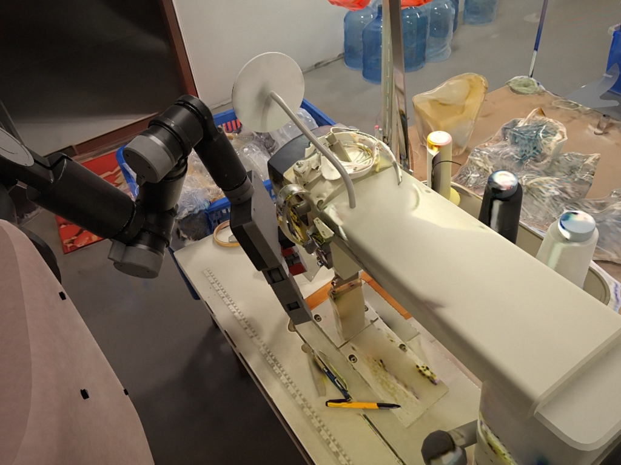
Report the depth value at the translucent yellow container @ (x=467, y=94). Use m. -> around 1.272 meters
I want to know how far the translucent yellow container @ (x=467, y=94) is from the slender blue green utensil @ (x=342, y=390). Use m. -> around 0.863 meters
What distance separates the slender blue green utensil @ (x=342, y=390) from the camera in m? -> around 0.835 meters
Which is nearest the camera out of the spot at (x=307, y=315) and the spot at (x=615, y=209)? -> the spot at (x=307, y=315)
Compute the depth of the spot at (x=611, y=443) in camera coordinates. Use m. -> around 0.410 meters
